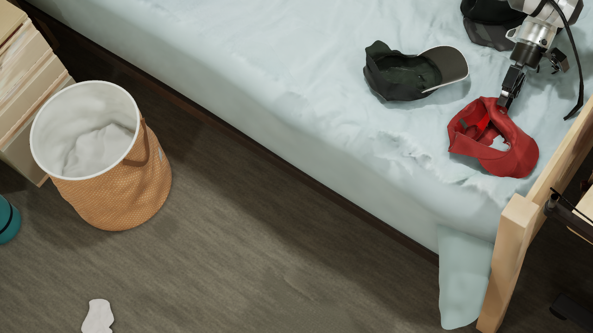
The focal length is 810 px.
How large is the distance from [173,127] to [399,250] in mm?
1023

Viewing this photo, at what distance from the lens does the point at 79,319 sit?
290.2cm

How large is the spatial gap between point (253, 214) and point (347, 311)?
1.663ft

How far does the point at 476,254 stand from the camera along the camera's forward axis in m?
2.13

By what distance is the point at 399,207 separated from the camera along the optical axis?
2282 millimetres

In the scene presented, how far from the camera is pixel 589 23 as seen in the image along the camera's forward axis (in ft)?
7.23

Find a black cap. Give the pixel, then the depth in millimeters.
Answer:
(433, 73), 2232 millimeters

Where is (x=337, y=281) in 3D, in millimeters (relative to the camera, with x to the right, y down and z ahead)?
(145, 404, 2836)

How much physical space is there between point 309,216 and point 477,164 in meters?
0.99

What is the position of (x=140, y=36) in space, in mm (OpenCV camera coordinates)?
(-496, -412, 2563)

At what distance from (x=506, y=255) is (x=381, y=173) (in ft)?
1.28

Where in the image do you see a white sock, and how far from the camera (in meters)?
[96, 315], 2.889 meters

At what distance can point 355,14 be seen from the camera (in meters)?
2.35

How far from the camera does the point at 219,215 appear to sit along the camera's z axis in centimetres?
300.6

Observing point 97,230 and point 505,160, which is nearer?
point 505,160

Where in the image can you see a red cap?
[522, 157]

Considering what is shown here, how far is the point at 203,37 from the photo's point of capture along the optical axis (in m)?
2.38

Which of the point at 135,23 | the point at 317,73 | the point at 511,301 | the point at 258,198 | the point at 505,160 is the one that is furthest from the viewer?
the point at 258,198

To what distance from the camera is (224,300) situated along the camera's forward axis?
2.86 m

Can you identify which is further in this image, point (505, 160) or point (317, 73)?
point (317, 73)

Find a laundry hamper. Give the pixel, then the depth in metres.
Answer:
(96, 134), 3.019 metres
